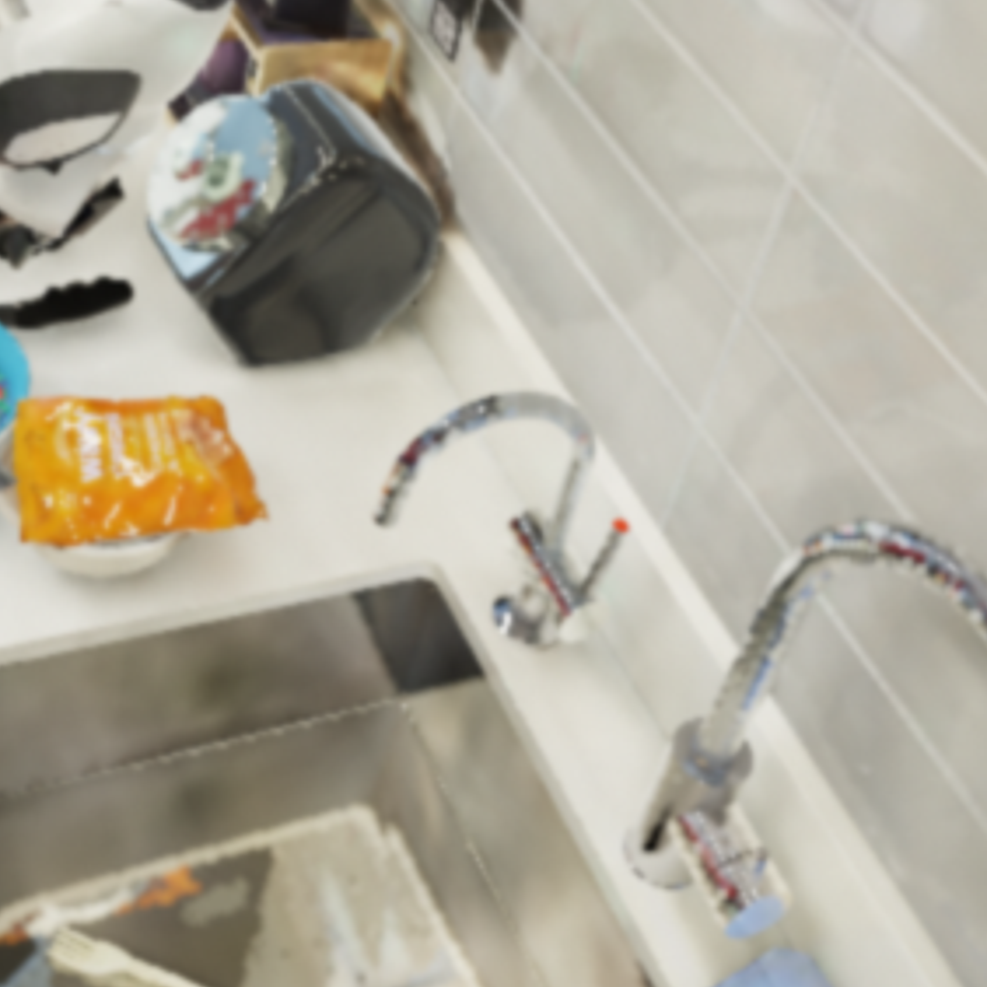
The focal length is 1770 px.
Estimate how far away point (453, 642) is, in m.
1.319
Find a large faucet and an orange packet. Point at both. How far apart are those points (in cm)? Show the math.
Large faucet: pixel (691, 803), depth: about 108.7 cm
Orange packet: pixel (166, 446), depth: about 120.9 cm
Gap across the image: about 40.9 cm
Depth gap = 120.9 - 108.7 = 12.2 cm
Total distance = sqrt(gap across the image^2 + depth gap^2) = sqrt(40.9^2 + 12.2^2) = 42.7 cm
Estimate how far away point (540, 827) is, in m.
1.228
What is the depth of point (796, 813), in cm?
110.6
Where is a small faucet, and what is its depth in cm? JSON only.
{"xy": [561, 572], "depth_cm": 121.7}
